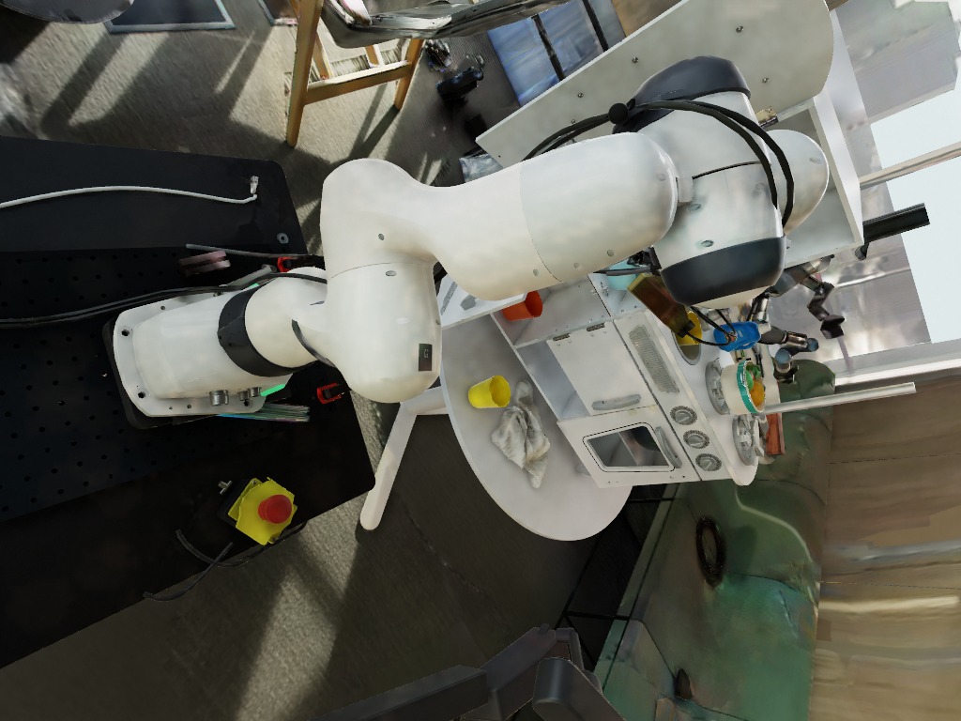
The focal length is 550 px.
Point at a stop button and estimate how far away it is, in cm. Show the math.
Pixel: (249, 503)
Endpoints: (232, 490), (287, 526)
Apparent span = sqrt((287 - 232)^2 + (526 - 490)^2) = 66 px
Physical span: about 9.5 cm
Distance = focal length * physical span / apparent span = 550 * 9.5 / 66 = 79.2 cm
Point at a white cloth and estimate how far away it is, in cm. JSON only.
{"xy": [513, 429], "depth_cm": 137.1}
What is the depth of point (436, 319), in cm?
55.4
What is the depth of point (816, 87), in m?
0.809
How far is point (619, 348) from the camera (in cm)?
124.1
